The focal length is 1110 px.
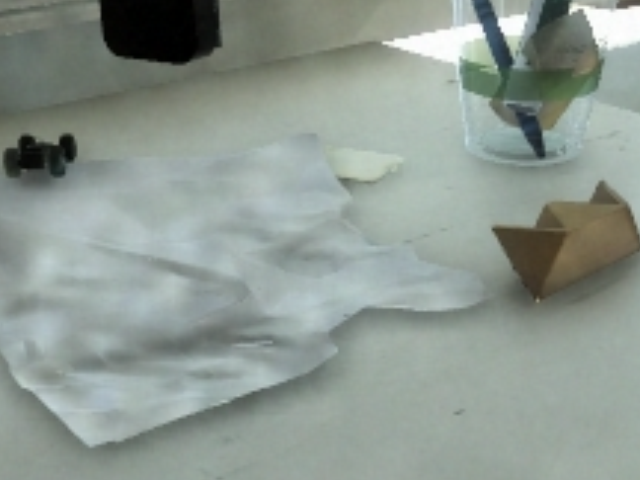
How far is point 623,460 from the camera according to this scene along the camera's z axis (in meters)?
0.285

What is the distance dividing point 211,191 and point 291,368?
0.519ft

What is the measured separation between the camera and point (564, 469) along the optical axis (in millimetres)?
282

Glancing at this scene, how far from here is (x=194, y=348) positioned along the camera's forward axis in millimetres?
331

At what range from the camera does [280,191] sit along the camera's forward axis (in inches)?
18.25

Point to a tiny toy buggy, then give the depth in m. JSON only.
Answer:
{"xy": [19, 158], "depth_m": 0.480}

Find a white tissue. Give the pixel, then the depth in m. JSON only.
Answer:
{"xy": [143, 324], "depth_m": 0.343}

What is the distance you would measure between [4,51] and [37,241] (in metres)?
0.196

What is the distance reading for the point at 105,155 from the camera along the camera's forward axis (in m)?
0.514

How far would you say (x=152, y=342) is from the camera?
0.333 meters

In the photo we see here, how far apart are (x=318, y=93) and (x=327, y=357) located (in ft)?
0.996

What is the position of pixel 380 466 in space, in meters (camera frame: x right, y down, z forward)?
(0.016, 0.058, 0.284)

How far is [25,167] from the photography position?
0.474 metres

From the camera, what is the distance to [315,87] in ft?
2.021

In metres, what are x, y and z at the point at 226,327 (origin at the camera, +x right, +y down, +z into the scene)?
(-0.029, 0.027, 0.339)
